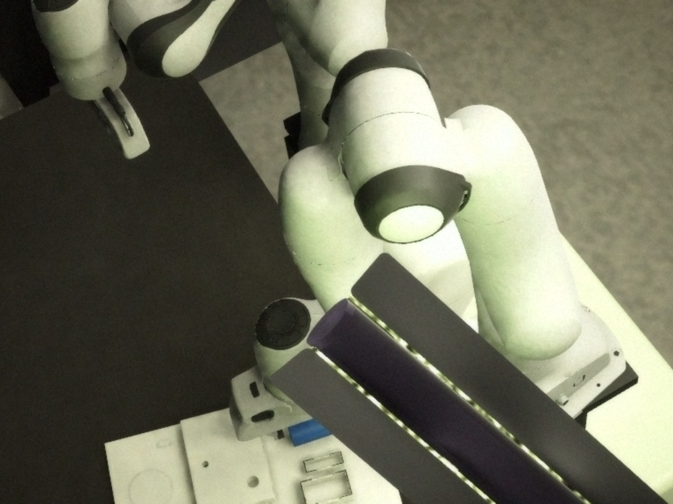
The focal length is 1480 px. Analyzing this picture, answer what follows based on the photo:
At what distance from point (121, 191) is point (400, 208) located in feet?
3.151

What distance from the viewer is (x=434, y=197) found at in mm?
1474

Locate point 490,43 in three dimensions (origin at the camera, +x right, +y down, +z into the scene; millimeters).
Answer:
(376, -512, 3619)

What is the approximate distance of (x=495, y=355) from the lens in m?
1.245

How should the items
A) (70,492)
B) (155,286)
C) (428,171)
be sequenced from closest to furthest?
1. (428,171)
2. (70,492)
3. (155,286)

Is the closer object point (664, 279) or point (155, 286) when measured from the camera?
point (155, 286)

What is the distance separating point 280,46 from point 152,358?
1.644 metres

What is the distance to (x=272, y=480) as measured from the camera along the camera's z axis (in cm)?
205.4

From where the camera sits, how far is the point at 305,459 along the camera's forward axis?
2.066 meters

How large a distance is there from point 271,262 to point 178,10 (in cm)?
57.5

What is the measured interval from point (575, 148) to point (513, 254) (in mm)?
1819

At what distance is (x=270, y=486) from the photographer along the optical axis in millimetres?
2035

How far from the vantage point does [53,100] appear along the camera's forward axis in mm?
2449

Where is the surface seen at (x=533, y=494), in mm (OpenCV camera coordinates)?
(166, 205, 1247)

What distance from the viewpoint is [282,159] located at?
3.500 meters

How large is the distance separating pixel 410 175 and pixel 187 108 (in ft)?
3.304

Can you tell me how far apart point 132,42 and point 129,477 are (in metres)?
0.643

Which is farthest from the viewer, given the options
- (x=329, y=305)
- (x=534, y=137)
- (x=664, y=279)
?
(x=534, y=137)

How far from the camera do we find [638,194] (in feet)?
11.002

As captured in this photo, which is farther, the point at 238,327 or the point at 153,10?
the point at 238,327

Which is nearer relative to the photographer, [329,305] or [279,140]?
[329,305]

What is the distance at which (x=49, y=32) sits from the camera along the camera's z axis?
1.786 meters

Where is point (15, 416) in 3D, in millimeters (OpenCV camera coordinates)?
(-465, 239, 2153)
